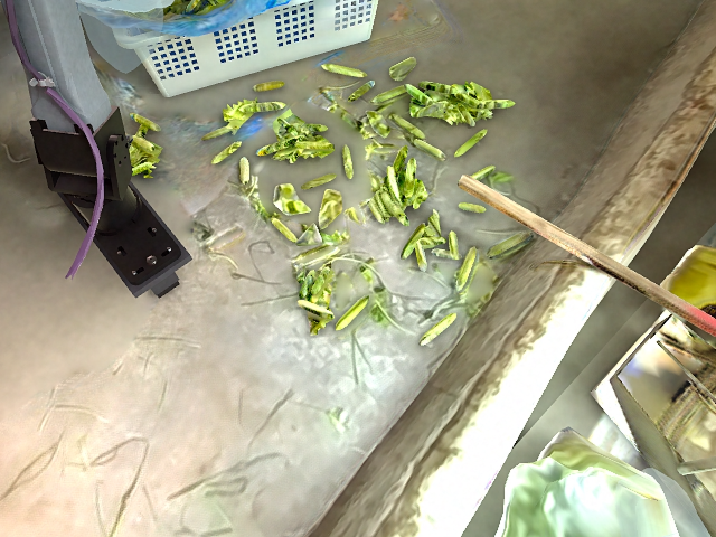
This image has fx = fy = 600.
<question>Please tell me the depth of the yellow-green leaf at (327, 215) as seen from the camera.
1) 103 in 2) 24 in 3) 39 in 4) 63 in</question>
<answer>3</answer>
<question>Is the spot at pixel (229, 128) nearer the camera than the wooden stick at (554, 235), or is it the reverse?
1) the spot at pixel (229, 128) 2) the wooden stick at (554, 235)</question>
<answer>2</answer>
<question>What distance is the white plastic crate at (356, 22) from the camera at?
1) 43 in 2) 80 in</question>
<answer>1</answer>
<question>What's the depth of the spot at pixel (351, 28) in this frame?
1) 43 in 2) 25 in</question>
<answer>1</answer>
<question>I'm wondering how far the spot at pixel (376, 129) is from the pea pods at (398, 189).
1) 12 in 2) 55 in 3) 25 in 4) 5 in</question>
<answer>4</answer>
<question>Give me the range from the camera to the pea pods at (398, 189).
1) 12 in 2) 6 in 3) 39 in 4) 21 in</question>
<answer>3</answer>
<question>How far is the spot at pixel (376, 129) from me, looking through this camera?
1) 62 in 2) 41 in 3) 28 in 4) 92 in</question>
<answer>2</answer>
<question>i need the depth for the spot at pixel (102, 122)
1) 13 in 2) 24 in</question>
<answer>2</answer>
